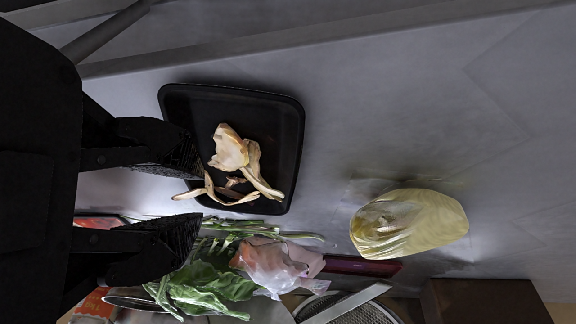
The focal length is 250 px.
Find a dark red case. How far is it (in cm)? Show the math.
Position in the image: (390, 271)
Endpoints: (326, 263), (399, 271)
Size in the image = sqrt((399 - 326)^2 + (271 - 263)^2) = 73 px
Real size ≈ 15.6 cm
Distance = focal length * real size / size in the image = 250 * 15.6 / 73 = 53.4 cm
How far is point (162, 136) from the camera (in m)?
0.13
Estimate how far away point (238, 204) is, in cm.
37.2
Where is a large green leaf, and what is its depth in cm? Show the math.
Position in the image: (186, 299)
Endpoints: (170, 294), (250, 320)
Size in the image = sqrt((250 - 170)^2 + (320 - 294)^2) = 84 px
Real size ≈ 16.5 cm
Distance = focal length * real size / size in the image = 250 * 16.5 / 84 = 49.1 cm
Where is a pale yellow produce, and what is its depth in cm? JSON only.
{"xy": [419, 218], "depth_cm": 30.1}
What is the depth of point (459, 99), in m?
0.23
